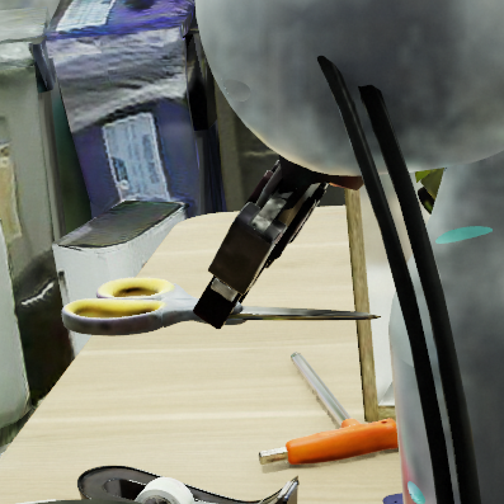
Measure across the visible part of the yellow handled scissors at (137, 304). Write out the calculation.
Actual span: about 8.7 cm
Endpoints: (62, 315), (194, 297)
Span in pixels = sqrt((194 - 62)^2 + (315 - 297)^2) = 133 px
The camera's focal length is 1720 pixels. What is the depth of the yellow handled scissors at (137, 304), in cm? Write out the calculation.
Distance from the camera = focal length * actual span / span in pixels = 1720 * 8.7 / 133 = 112.5 cm
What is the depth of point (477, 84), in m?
0.449
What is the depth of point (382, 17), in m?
0.438
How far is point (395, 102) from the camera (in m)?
0.449
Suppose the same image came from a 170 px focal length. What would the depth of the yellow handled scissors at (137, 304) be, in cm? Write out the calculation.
Distance from the camera = focal length * actual span / span in pixels = 170 * 8.7 / 133 = 11.1 cm
